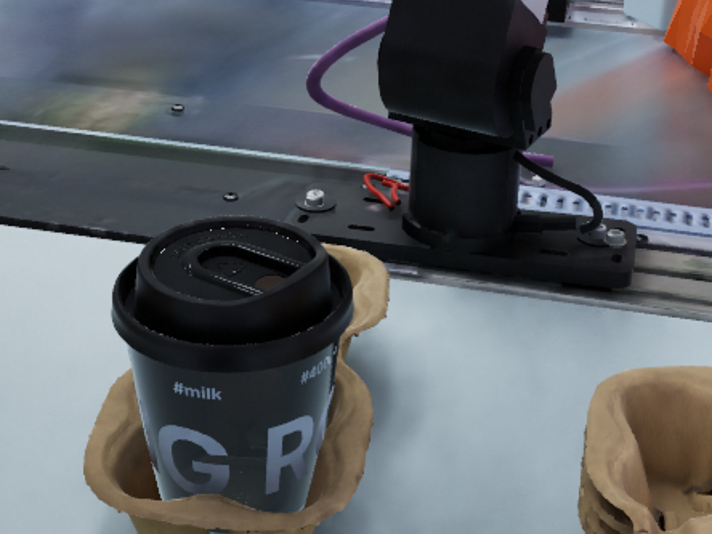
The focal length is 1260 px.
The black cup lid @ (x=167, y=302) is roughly 3.5in across.
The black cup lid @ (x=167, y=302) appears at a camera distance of 17.4in.
